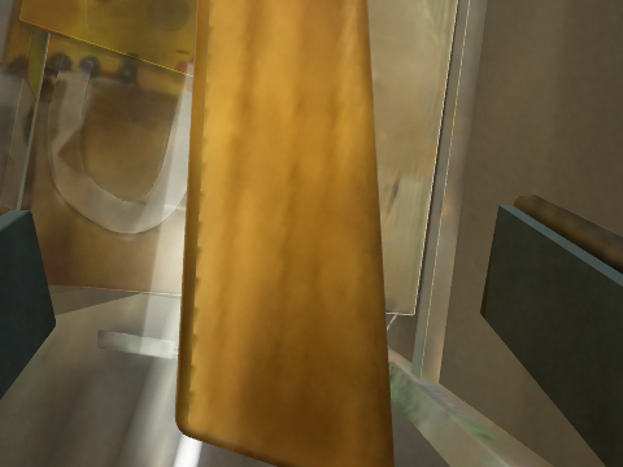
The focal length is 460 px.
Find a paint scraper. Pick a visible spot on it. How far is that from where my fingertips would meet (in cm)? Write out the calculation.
Where the fingertips would meet: at (266, 264), depth ≈ 7.7 cm
Paint scraper: at (305, 77), depth ≈ 8.4 cm
Ahead = object depth - fingertip depth = 8.4 - 7.7 = 0.7 cm
Right of the fingertips ≈ 0.7 cm
Down from the fingertips ≈ -3.4 cm
Total distance = √(ahead² + right² + down²) = √(0.7² + 0.7² + (-3.4)²) = 3.5 cm
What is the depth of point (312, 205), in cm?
8.2
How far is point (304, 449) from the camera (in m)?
0.080
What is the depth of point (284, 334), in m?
0.081
